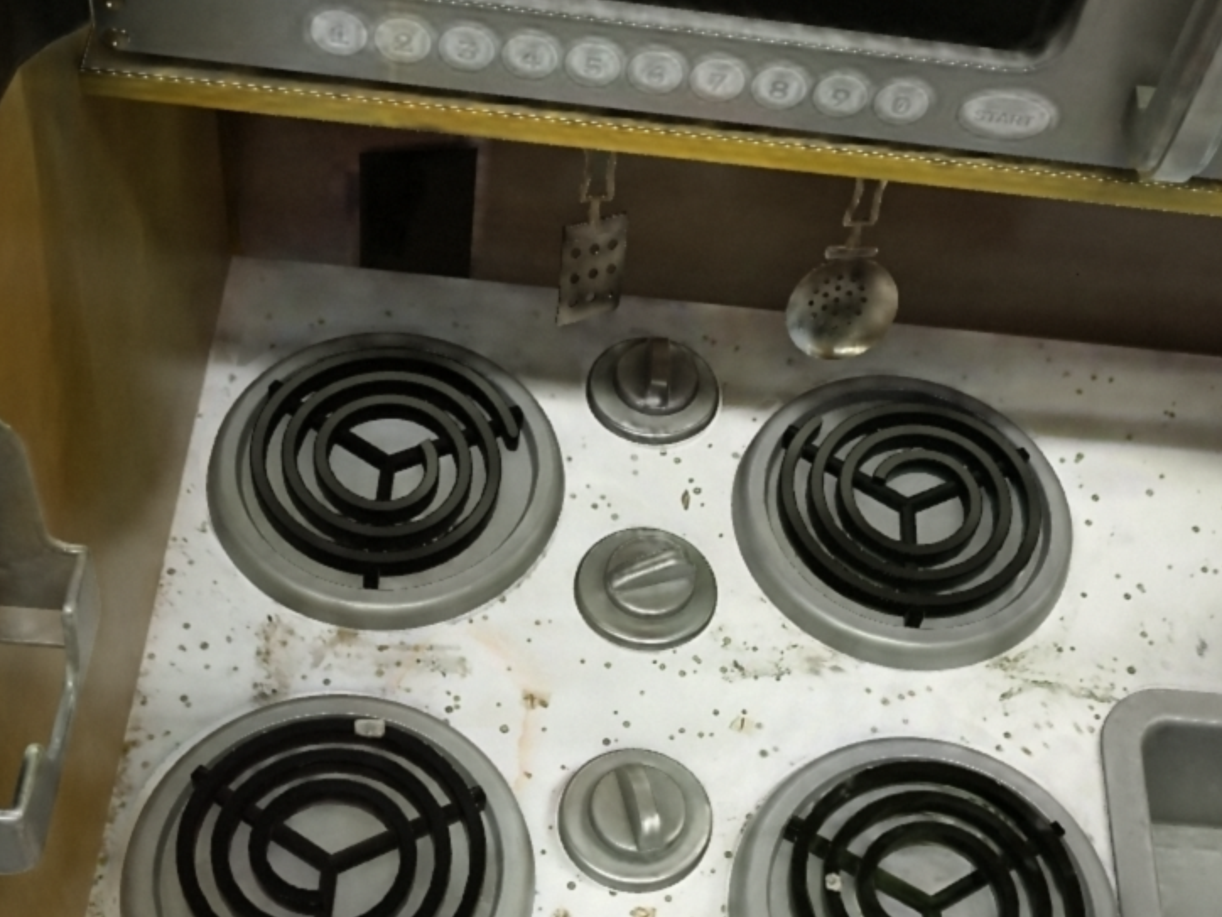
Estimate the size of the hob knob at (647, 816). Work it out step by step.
Physical size ~ 3.4 cm
Endpoints: (592, 788), (681, 833)
Apparent size = sqrt((681 - 592)**2 + (833 - 788)**2) = 100 px
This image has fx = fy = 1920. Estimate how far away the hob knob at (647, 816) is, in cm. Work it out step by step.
Distance from the camera = focal length * physical size / apparent size = 1920 * 3.4 / 100 = 65.3 cm
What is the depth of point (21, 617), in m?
0.445
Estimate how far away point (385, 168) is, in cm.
75.1
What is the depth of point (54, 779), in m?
0.417
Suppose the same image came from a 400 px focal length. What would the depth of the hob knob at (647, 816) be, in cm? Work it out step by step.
Distance from the camera = focal length * physical size / apparent size = 400 * 3.4 / 100 = 13.6 cm
